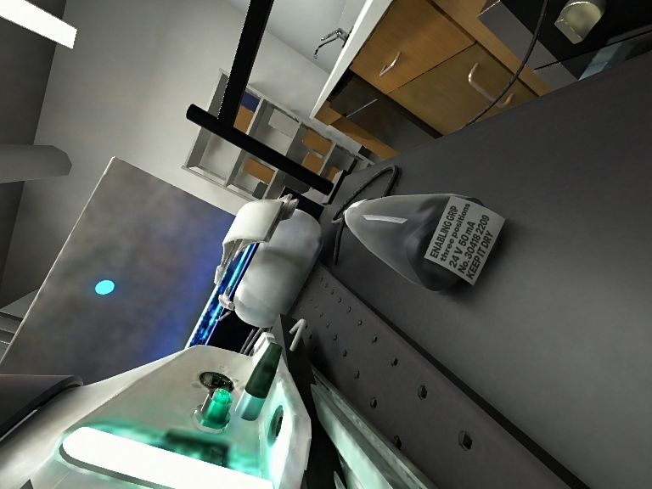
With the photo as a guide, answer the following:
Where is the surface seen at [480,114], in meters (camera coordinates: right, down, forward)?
(0.177, -0.149, 0.297)

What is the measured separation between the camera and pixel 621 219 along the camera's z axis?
90 mm

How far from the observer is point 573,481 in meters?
0.069

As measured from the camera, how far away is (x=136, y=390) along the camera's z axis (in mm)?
127

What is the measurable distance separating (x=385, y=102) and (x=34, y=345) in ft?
3.397

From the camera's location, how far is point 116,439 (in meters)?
0.091

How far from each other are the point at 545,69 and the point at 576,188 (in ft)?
1.398

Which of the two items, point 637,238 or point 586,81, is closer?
point 637,238

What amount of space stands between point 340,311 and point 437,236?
13.4 centimetres

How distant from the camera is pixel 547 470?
2.76 inches

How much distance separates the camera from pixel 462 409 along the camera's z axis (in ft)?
0.319

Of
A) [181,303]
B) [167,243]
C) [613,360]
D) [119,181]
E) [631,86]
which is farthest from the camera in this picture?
[181,303]

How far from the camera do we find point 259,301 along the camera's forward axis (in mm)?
339

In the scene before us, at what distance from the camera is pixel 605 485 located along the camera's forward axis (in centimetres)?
6.8

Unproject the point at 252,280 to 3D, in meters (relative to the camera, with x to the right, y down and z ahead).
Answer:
(-0.096, 0.047, 0.339)

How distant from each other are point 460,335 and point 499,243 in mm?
50

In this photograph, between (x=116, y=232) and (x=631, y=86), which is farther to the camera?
(x=116, y=232)
